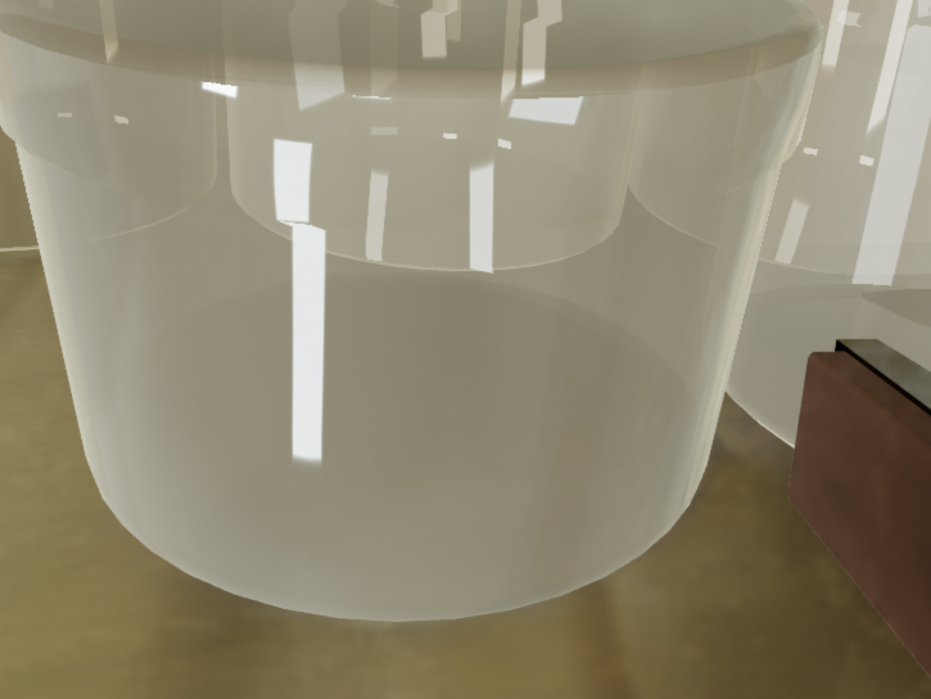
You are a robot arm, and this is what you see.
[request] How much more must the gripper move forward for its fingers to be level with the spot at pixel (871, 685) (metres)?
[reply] 0.011 metres in the pointing direction.
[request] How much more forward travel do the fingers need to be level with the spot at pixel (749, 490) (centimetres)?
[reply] About 4.2 centimetres along the axis.
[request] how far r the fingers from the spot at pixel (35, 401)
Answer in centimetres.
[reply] Roughly 9.1 centimetres.
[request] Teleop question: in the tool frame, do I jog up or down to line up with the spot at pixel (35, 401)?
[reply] Shift down.
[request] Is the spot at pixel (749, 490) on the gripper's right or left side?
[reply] Easy: right.
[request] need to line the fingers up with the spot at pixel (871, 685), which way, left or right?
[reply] Right!
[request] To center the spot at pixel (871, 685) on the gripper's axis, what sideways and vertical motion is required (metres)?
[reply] Move 0.056 metres to the right and 0.040 metres down.
